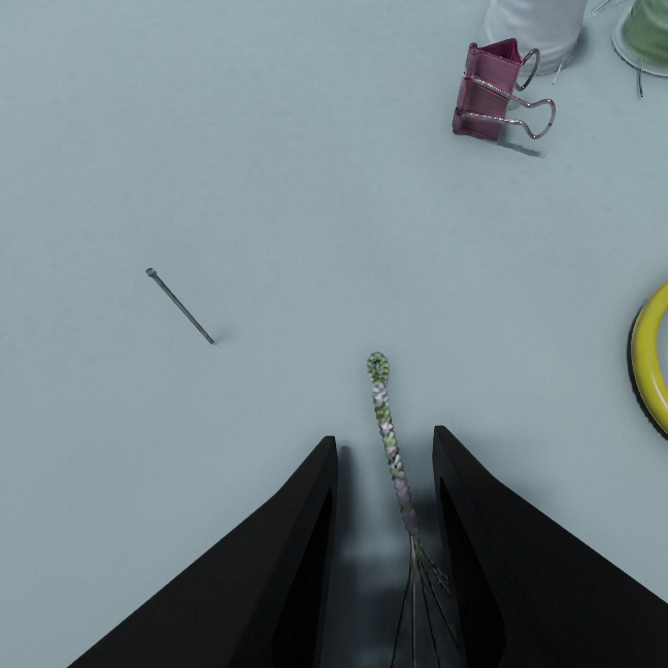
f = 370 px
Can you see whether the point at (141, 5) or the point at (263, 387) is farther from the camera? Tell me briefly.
That would be the point at (141, 5).
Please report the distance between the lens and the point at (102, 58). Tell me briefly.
Around 225 mm.
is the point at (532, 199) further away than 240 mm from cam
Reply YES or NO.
NO
